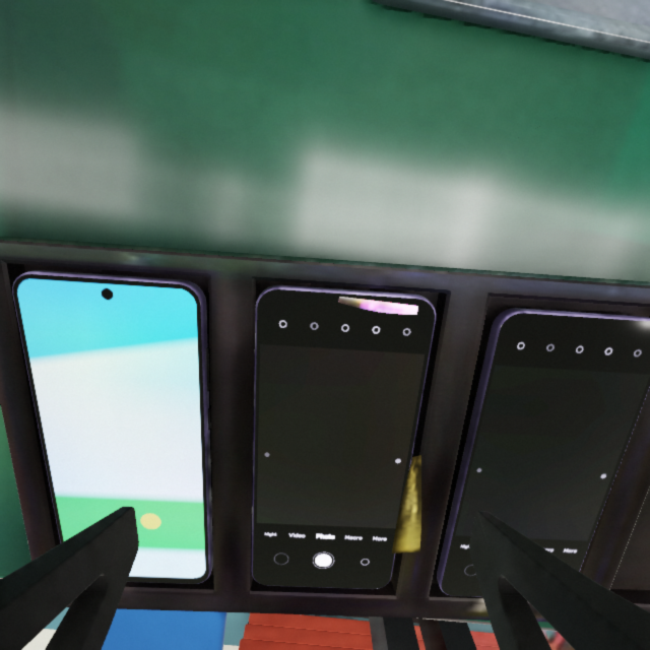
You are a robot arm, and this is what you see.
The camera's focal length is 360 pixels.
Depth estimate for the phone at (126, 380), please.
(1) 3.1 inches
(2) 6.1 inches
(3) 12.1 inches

2

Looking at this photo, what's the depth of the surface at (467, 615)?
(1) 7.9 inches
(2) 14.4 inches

1

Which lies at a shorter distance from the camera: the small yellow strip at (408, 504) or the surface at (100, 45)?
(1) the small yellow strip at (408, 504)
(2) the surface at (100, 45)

2

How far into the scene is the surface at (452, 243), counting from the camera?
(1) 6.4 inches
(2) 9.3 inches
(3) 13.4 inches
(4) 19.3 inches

1

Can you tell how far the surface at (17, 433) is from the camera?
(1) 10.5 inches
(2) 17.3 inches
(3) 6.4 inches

3

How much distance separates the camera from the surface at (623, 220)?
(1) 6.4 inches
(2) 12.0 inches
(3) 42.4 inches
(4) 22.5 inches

1

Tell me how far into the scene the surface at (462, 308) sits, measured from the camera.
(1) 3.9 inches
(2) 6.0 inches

2

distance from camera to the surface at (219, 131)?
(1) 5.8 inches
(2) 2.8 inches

1

